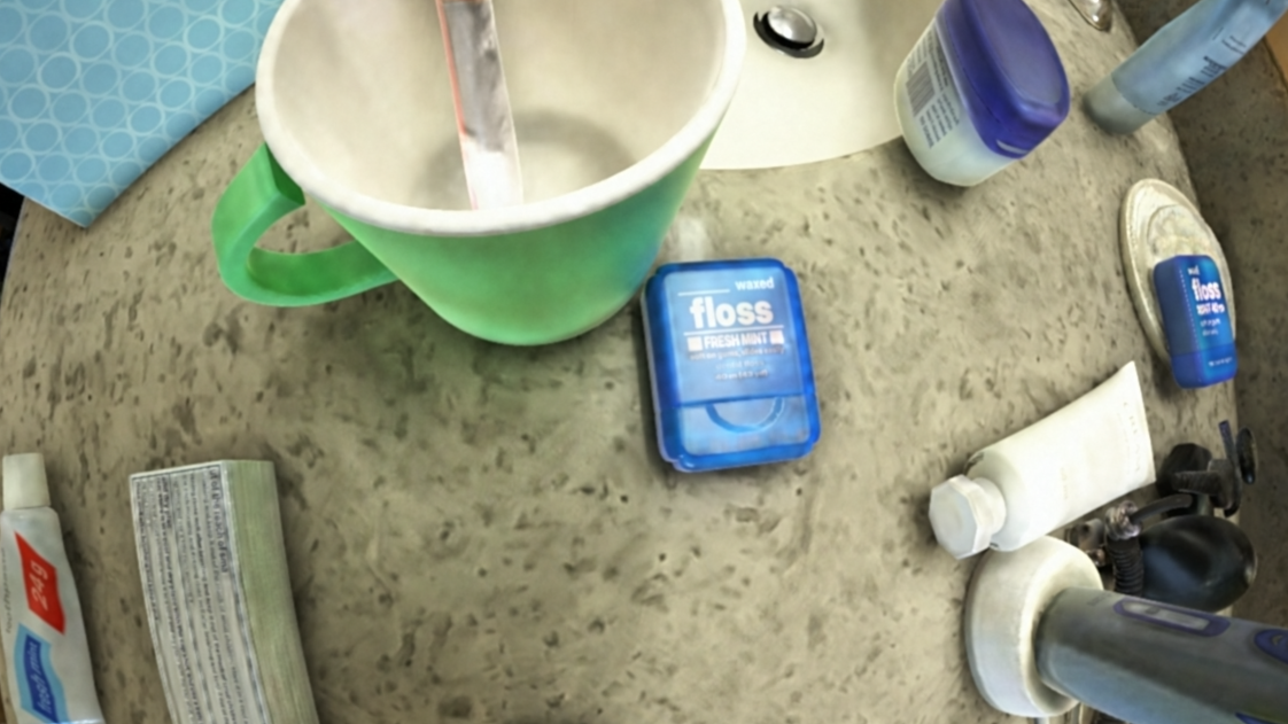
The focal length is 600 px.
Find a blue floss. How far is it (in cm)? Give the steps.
Location: (752, 372)
Opposite edges: (718, 259), (743, 465)
Apparent size = √((743 - 718)² + (465 - 259)²) = 208 px
Actual size ≈ 5.1 cm
Distance from the camera = focal length · actual size / apparent size = 600 · 5.1 / 208 = 14.7 cm
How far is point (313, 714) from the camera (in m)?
0.143
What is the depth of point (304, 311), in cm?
15.7
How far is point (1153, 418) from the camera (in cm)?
15.4
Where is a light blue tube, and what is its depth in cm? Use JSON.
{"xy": [1143, 79], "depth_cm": 12.8}
